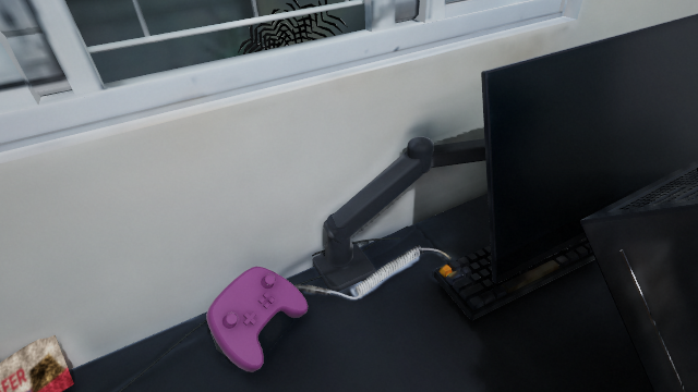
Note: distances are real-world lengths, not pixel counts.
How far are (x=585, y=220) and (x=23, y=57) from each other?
60.6cm

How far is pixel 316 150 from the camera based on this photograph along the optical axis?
23.86 inches

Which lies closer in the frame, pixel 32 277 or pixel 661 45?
pixel 32 277

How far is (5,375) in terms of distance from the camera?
53.9cm

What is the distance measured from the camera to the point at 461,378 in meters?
0.552

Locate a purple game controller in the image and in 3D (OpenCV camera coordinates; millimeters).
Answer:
(266, 289), at (-130, 147, 608)

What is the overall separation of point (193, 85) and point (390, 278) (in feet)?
1.486

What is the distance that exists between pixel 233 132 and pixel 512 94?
1.225 feet

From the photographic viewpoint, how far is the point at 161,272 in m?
0.592

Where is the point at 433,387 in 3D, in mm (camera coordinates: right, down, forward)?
(120, 271, 544)

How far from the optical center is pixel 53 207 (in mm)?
468

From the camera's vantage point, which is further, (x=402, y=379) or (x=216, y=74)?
(x=402, y=379)

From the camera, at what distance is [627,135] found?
2.074ft

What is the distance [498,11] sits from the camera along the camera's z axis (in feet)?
2.220

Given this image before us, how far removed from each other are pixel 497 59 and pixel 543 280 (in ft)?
1.296

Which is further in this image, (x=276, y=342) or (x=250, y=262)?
(x=250, y=262)

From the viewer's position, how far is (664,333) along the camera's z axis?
1.034 ft

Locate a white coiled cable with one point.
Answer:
(383, 271)

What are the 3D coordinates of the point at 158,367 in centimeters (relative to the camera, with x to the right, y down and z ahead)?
(-29.2, 26.4, 59.0)
